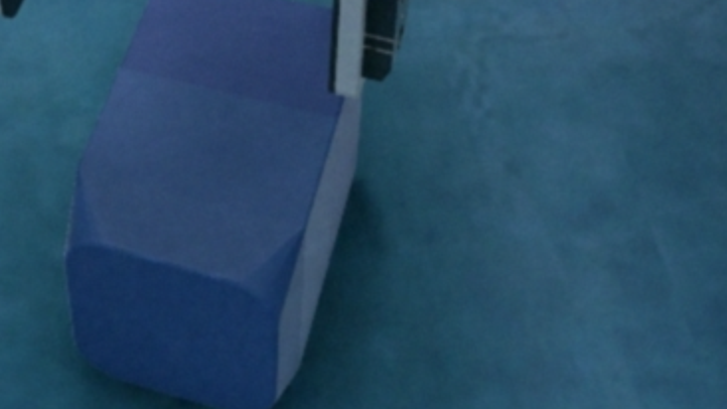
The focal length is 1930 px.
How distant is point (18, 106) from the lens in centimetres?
58.4

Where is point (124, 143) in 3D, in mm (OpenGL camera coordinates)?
(-61, 15, -492)

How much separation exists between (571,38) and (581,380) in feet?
0.413

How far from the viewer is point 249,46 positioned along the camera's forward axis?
514 millimetres

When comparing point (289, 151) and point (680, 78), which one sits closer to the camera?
point (289, 151)

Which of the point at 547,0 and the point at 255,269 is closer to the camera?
the point at 255,269

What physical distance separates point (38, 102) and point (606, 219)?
0.175 m

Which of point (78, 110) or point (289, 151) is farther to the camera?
point (78, 110)

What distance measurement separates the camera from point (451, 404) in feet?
1.741

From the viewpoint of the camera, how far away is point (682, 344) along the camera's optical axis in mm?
546

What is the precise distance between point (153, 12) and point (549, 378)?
0.486 feet

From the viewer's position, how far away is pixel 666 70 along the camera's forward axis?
60.6 cm

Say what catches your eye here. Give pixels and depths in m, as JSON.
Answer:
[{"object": "blue block", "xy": [181, 225], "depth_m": 0.479}]

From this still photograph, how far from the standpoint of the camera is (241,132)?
497 mm

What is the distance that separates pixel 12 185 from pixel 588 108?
0.176 meters

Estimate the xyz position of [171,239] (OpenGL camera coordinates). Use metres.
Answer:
(-0.047, -0.009, -0.477)

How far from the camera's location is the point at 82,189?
484 millimetres

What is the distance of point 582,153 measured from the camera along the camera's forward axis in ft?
1.919
